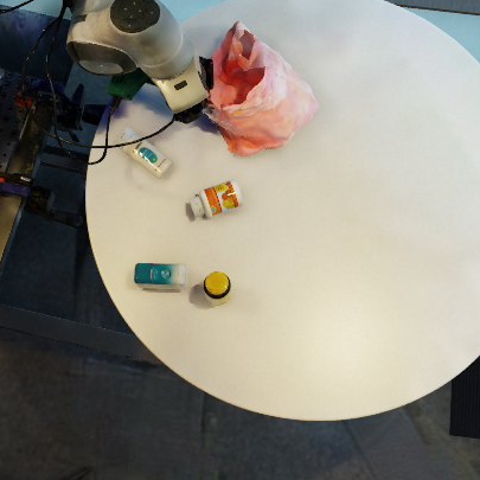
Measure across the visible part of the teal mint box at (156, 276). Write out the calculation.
Physical span ≈ 9.7 cm
Opposite edges: (133, 276), (187, 276)
Span in pixels = 187 - 133 = 54 px
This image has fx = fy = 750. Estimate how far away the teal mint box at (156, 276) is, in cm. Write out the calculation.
Distance = focal length × physical span / span in pixels = 750 × 9.7 / 54 = 134.7 cm
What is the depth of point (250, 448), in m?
2.344
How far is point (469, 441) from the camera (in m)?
2.361
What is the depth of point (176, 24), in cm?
111.7
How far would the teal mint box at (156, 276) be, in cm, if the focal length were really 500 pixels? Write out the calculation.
Distance = focal length × physical span / span in pixels = 500 × 9.7 / 54 = 89.8 cm
